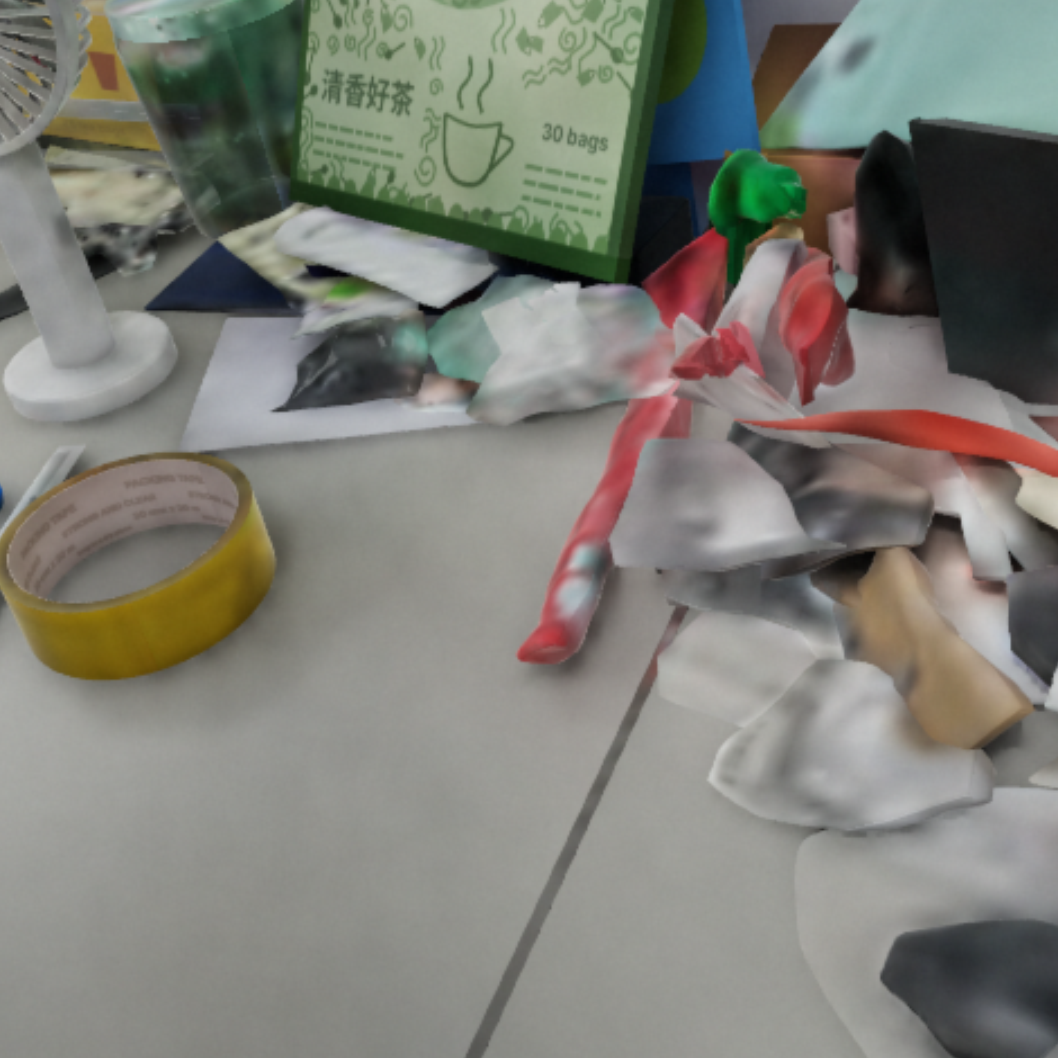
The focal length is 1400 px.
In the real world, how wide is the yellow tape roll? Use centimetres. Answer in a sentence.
The yellow tape roll is roughly 8.2 cm across.
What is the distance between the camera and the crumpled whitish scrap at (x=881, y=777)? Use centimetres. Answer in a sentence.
The crumpled whitish scrap at (x=881, y=777) has a depth from the camera of 36.7 cm.
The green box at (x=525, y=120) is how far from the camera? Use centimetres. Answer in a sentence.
The distance from the camera to the green box at (x=525, y=120) is 55.9 cm.
